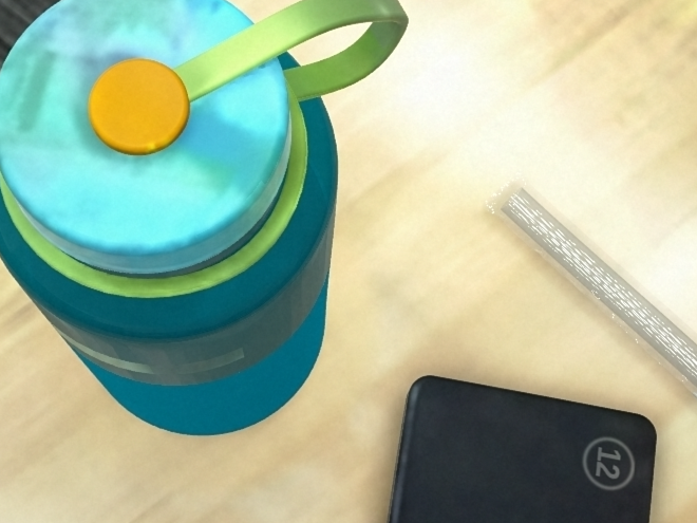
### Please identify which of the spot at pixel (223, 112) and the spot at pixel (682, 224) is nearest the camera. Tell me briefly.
the spot at pixel (223, 112)

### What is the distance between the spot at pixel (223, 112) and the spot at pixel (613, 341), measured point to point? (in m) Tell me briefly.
Just about 0.251 metres.

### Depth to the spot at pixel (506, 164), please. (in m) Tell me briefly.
I'd say 0.521 metres.

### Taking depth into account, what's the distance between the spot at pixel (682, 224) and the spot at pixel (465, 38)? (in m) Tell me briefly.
Straight line: 0.113 metres.

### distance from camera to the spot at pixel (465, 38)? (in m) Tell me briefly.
Depth: 0.535 metres.

